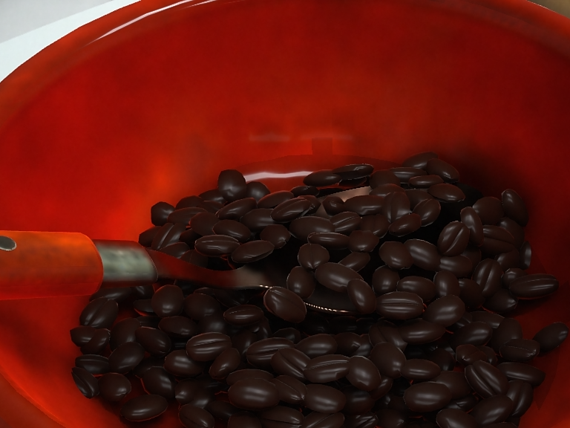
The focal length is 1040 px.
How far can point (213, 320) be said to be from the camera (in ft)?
0.790

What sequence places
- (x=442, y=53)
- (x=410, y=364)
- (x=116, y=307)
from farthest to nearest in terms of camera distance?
(x=442, y=53), (x=116, y=307), (x=410, y=364)

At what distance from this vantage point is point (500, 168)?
266 mm

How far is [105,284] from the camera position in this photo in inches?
8.14

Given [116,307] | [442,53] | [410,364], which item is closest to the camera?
[410,364]

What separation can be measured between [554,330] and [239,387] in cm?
7.2

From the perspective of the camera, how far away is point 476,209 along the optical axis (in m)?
0.252

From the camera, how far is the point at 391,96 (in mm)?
279

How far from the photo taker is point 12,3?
99.9 centimetres

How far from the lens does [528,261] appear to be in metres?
0.255

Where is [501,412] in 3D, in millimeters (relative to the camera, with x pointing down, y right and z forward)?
(42, 45, 221)

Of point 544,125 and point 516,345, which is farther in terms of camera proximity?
point 544,125

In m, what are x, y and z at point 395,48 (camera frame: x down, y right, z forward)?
(-0.043, 0.029, 0.274)

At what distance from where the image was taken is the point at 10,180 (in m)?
0.238

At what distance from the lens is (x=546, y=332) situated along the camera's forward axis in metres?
0.235

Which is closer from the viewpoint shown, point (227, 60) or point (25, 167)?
point (25, 167)

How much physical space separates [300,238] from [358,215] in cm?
1.5

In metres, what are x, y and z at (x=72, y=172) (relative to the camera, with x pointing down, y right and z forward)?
(-0.010, -0.053, 0.257)

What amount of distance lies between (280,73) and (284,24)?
0.014 m

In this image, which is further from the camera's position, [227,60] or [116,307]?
[227,60]

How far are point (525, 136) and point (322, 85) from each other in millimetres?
56

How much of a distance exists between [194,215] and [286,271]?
0.027m

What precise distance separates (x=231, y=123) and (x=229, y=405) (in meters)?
0.084
